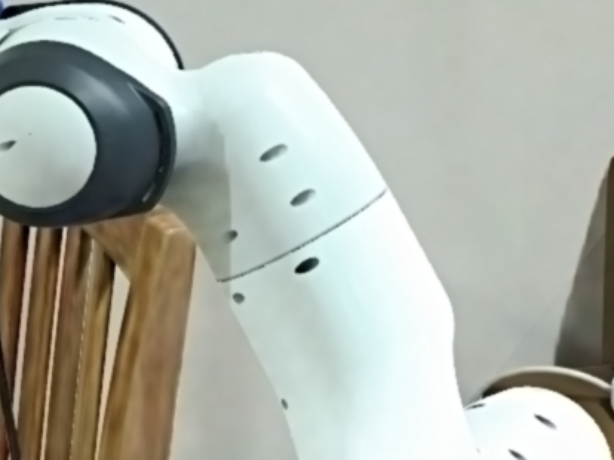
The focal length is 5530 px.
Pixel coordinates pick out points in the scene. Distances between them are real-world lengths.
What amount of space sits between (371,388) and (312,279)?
6.8cm

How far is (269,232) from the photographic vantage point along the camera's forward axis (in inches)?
120.38

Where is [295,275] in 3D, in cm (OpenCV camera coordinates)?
(-0.6, 2.5, 306.0)

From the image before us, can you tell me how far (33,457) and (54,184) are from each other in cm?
108.2

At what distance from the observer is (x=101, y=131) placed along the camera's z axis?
301.3 centimetres

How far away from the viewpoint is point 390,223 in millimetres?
3084

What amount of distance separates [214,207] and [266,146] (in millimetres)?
46

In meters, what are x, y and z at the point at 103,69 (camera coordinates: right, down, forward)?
(-0.112, -0.088, 3.031)

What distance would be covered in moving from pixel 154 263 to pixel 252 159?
2.591ft

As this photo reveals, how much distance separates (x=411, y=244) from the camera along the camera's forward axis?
3095 millimetres

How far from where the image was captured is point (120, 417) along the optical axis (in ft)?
12.696

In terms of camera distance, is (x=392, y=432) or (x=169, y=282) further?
(x=169, y=282)

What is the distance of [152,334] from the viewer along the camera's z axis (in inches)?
151.61

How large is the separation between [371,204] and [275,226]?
2.33 inches

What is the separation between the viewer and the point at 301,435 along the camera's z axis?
309.0 centimetres

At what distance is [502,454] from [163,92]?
28.0 cm

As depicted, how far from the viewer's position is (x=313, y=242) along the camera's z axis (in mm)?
3057

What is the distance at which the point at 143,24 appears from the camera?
3148 mm

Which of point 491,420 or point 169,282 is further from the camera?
point 169,282

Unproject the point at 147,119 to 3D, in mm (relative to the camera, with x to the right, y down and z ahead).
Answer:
(-87, -61, 3033)
